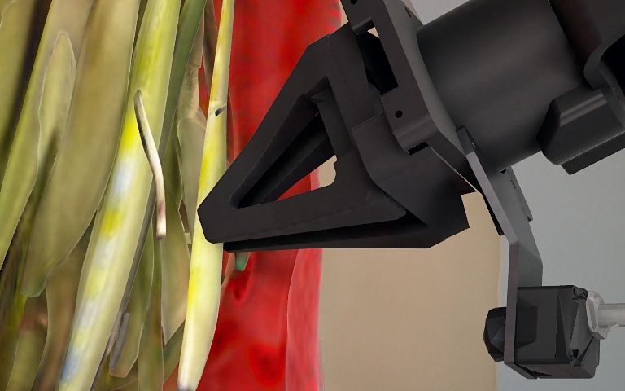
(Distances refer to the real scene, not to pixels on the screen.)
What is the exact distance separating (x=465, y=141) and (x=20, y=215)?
0.497 feet

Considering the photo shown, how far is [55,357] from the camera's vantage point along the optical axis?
0.50 meters

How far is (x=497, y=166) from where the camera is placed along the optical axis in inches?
19.55

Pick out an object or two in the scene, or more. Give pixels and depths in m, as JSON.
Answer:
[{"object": "broad green husk", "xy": [111, 269], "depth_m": 0.506}, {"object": "slim husk", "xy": [206, 292], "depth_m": 0.520}]

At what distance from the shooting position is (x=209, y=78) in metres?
0.59

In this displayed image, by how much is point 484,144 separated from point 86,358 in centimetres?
15.2

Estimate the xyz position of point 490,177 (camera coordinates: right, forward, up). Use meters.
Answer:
(0.058, 0.477, 0.006)

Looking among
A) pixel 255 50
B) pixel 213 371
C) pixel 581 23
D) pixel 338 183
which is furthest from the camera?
pixel 255 50

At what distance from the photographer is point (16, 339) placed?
52.1 cm

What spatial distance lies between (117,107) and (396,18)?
0.11 m

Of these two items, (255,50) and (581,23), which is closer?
(581,23)

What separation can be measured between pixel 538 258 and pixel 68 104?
170mm

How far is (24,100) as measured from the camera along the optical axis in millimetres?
514

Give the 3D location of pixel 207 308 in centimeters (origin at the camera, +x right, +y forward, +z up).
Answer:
(-3.7, 51.8, -4.0)

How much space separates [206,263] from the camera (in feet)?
1.72

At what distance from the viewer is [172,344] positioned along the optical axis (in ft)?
1.86

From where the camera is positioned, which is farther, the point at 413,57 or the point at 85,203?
the point at 85,203

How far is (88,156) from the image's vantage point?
508 mm
